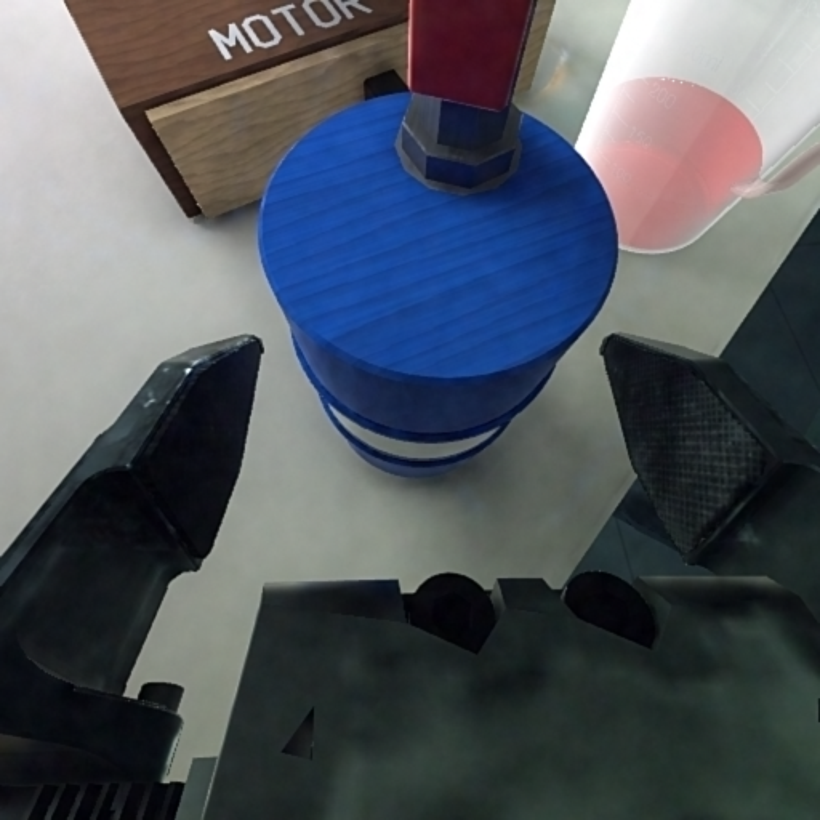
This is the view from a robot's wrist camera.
Compute the distance along the gripper's forward axis from the finger tips to the spot at pixel column 76, row 285. No need to be exact.
Roughly 7 cm ahead of the tips.

lateral delta fingertips to the spot at pixel column 151, row 277
No need to be exact.
It comes to 11 cm to the left.

is the spot at pixel column 76, row 285 on the gripper's right side
no

Guess how far the spot at pixel column 151, row 277 is from the lens. No need to be exact.
The spot at pixel column 151, row 277 sits about 16 cm away.

